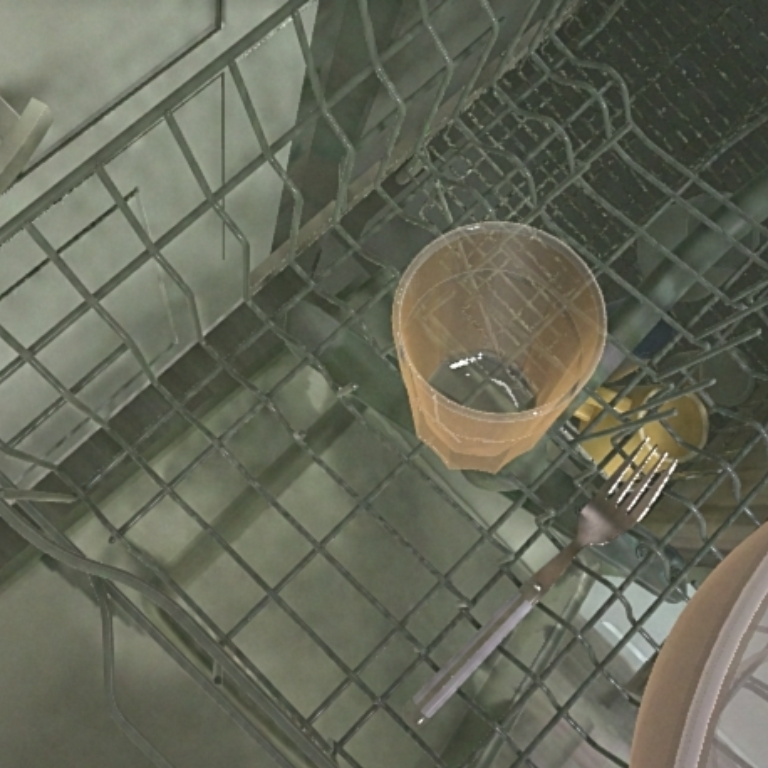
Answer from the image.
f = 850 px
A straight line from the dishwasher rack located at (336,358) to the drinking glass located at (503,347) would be 100 millimetres long.
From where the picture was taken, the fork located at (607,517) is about 477 millimetres away.
